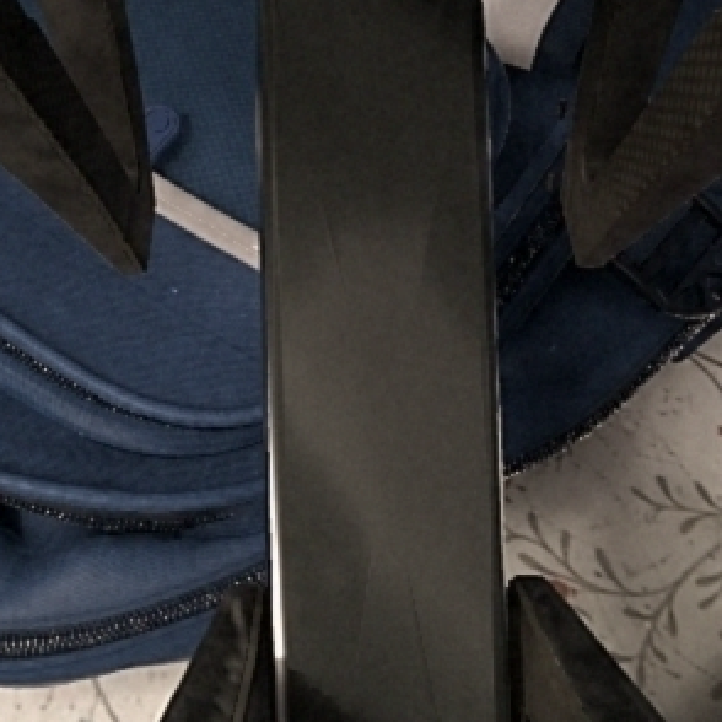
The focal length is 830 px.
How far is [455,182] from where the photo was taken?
10.1 centimetres

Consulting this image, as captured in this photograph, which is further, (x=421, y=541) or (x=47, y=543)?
(x=47, y=543)

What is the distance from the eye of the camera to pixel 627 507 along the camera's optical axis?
24.5 cm

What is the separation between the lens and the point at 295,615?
8.7 cm

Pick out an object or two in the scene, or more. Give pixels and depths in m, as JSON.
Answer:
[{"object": "black stapler", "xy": [399, 399], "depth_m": 0.094}]

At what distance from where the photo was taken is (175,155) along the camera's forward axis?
222 millimetres

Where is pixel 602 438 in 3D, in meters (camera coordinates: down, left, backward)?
(0.024, -0.072, -0.253)

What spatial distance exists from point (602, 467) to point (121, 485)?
0.468 ft

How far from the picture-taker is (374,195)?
0.101m

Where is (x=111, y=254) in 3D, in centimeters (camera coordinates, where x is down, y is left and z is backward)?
(-1.4, 3.4, -11.0)

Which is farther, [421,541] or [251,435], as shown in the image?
[251,435]

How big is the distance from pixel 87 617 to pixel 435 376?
120mm

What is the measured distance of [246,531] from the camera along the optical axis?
0.623ft

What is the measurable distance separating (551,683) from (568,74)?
201 millimetres

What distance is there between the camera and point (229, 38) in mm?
239

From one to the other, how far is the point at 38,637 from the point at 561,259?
6.39 inches

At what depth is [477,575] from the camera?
8.9 cm
